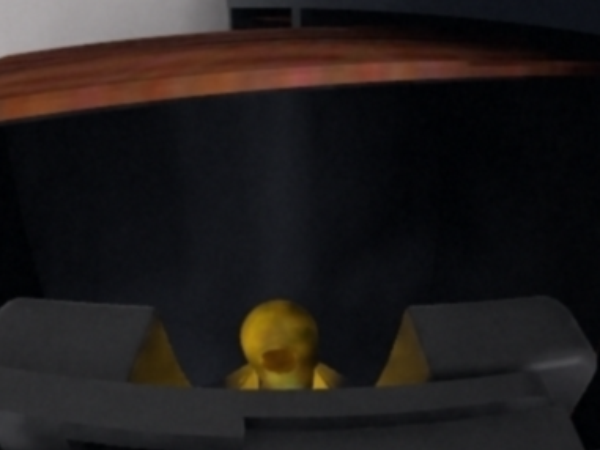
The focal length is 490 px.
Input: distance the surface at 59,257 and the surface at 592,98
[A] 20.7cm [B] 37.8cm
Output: A
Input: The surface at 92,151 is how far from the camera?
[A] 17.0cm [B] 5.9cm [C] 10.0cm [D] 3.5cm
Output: A
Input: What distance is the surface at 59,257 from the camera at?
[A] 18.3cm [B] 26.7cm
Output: A
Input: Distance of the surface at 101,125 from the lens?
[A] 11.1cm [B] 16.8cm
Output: B
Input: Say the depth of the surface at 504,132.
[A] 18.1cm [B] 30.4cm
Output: A
